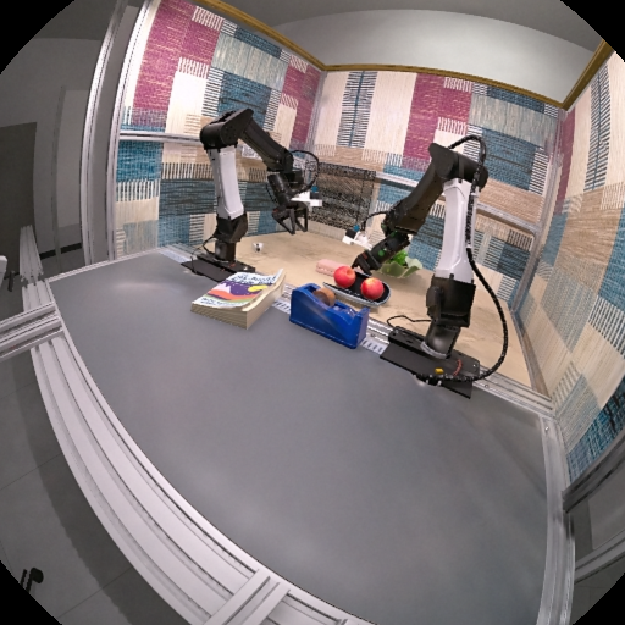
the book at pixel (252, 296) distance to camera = 54 centimeters
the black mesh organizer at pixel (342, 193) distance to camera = 118 centimeters
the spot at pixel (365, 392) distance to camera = 39 centimeters
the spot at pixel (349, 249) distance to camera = 121 centimeters
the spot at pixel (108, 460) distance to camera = 22 centimeters
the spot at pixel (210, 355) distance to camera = 41 centimeters
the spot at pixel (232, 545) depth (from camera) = 18 centimeters
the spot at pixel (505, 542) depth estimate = 17 centimeters
